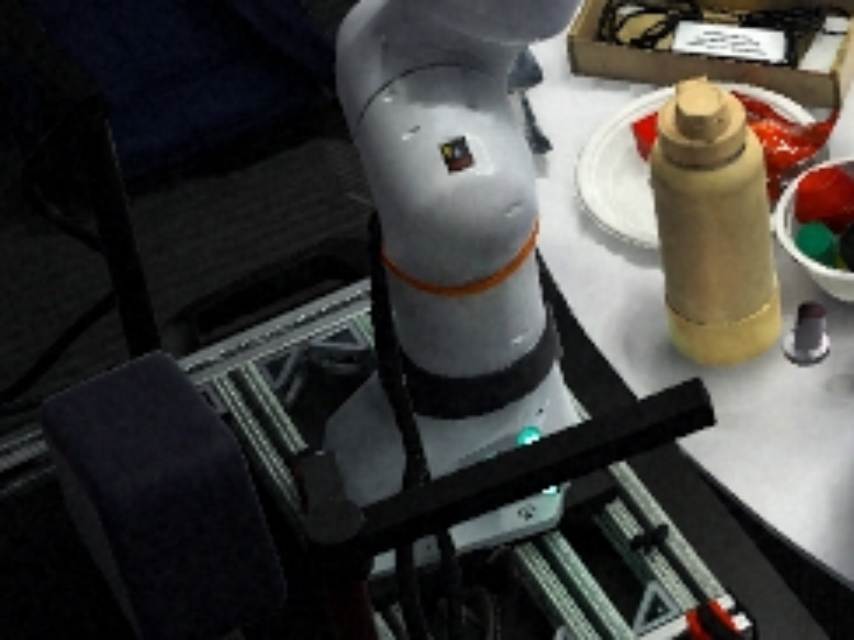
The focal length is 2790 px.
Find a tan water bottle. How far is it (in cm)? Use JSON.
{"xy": [726, 222], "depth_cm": 218.6}
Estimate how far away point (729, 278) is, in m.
2.225
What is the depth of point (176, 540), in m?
1.996
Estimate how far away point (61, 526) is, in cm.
219.7
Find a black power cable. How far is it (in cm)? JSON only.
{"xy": [635, 8], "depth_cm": 264.7}
